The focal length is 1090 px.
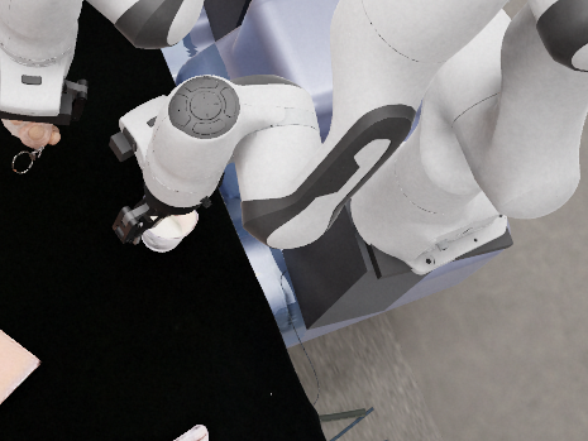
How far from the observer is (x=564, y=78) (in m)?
1.06

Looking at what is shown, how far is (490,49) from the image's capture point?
1185mm

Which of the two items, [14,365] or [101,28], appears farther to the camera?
[101,28]

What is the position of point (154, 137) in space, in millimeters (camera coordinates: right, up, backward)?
(-145, 87, -1133)

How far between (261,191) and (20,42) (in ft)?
0.95

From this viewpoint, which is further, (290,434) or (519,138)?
(290,434)

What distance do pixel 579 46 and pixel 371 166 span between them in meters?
0.25

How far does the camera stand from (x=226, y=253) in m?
1.46

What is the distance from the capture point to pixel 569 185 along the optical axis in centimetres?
117.0

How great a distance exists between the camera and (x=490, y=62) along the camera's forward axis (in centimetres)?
118.1

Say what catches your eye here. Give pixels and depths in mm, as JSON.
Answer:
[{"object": "plush animal keychain", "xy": [44, 132], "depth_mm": 1259}]

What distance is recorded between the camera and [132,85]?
1509mm

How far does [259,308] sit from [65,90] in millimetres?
397

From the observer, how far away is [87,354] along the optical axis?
136.8 centimetres

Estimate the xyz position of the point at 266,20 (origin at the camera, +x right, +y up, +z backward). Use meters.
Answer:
(-0.040, 0.287, -1.568)

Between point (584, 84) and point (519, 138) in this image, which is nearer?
point (584, 84)

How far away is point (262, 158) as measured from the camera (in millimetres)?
1124

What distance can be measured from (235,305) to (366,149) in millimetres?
476
